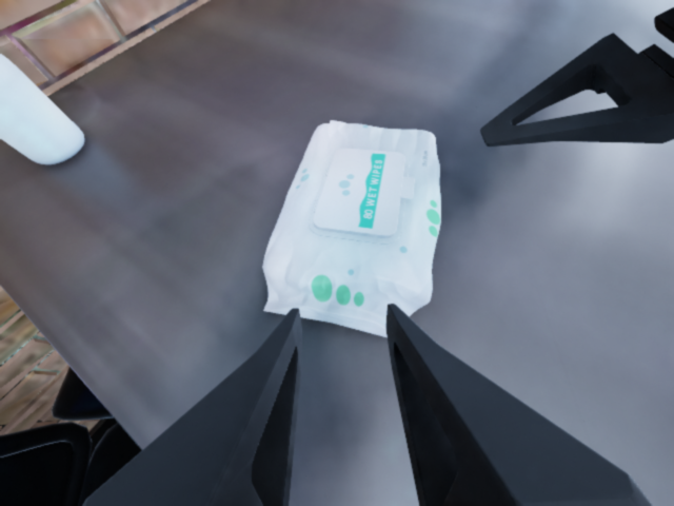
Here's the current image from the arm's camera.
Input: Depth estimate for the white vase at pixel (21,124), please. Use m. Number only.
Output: 0.275
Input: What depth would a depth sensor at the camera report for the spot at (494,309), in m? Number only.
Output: 0.212
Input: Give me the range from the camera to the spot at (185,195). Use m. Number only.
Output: 0.286
